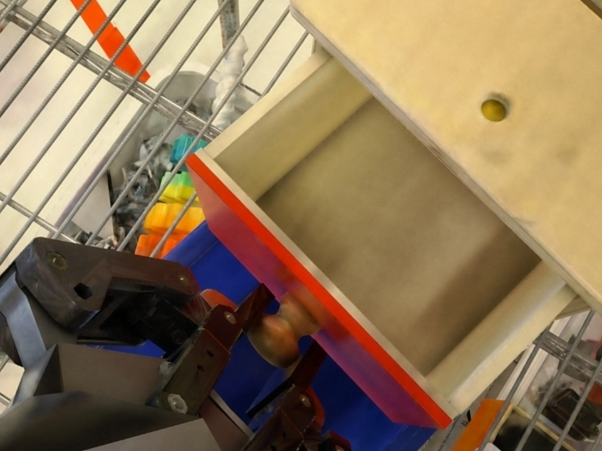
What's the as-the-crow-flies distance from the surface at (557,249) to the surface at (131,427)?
Approx. 5.6 inches
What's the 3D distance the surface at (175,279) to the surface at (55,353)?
Approx. 2.2 inches
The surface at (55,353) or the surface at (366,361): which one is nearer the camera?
The surface at (55,353)
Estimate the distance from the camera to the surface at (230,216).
Approx. 9.3 inches
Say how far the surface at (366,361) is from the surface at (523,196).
Approx. 2.8 inches
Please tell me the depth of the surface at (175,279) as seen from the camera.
Approx. 8.3 inches
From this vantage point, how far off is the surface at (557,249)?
Approx. 8.4 inches
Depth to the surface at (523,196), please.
Approx. 8.5 inches
